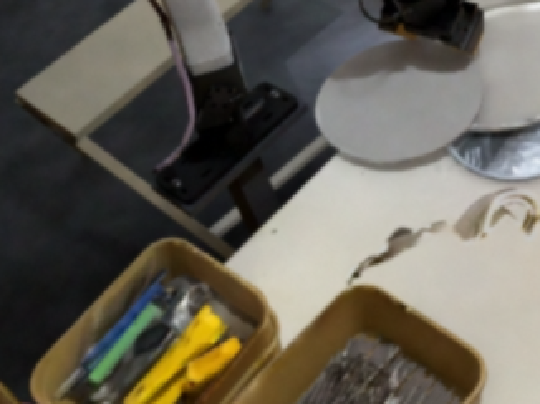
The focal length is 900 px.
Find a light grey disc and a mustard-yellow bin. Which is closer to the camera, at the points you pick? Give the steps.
Light grey disc: pixel (401, 76), depth ≈ 113.7 cm
Mustard-yellow bin: pixel (446, 360), depth ≈ 83.4 cm
Compare the depths: 83.4 < 113.7
Closer: mustard-yellow bin
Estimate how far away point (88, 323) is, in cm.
84.8
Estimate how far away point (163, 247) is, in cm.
88.5
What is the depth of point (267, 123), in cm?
114.3
